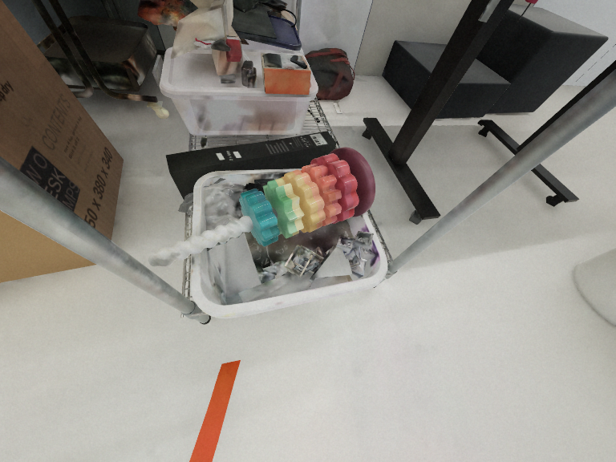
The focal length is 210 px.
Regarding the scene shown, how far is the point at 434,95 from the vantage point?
68.6 centimetres

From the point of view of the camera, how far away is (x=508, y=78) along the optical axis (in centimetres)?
126.1

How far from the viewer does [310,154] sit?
0.64m

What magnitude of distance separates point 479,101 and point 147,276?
5.846ft

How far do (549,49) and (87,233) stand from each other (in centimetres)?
200.4

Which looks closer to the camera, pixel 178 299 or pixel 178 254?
pixel 178 254

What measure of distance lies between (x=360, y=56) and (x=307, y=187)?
59.66 inches

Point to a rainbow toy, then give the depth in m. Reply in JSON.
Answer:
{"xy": [242, 224], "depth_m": 0.356}

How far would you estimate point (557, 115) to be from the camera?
96.5 cm

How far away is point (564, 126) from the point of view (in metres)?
0.23

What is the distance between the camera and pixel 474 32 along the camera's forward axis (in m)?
0.55

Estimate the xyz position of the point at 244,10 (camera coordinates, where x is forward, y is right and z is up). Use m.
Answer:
(0.812, -0.242, 0.836)

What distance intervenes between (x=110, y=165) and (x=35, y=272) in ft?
1.21

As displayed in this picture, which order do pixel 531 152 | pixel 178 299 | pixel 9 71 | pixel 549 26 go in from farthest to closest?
pixel 549 26, pixel 9 71, pixel 178 299, pixel 531 152

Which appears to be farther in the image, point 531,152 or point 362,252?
point 362,252

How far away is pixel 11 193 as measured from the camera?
140 mm

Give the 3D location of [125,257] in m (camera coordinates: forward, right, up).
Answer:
(0.244, -0.208, -0.031)

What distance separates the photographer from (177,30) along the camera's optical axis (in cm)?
54.9
